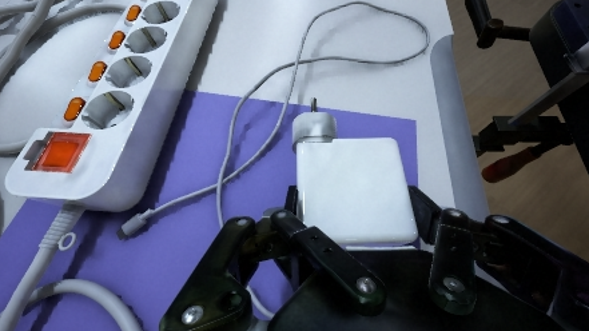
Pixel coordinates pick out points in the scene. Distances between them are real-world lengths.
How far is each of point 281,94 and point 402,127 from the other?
12.9 centimetres

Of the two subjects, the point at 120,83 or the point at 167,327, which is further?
the point at 120,83

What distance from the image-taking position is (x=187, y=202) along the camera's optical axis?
7.89 inches

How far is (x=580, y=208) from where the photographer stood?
85.3 cm

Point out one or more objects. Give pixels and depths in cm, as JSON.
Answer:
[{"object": "thin white cable", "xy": [132, 227], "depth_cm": 18.6}, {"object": "white power strip", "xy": [106, 160], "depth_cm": 17.4}]

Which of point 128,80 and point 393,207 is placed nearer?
point 393,207

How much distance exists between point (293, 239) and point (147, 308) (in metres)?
0.146

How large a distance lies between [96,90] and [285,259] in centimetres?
21.4

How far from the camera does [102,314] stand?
0.169 metres

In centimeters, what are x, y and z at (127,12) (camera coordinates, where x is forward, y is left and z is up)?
(26.0, 17.8, 16.4)

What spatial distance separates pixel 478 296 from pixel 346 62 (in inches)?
9.93

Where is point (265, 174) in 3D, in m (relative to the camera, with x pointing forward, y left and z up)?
(0.207, 0.025, -0.008)

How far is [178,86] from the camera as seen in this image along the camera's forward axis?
0.241m

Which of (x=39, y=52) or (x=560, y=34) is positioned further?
(x=39, y=52)

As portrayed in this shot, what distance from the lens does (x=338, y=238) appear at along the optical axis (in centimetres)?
13.3

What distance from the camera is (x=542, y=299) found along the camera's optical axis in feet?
0.277

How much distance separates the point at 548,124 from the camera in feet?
0.716

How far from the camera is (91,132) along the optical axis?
18.5 centimetres
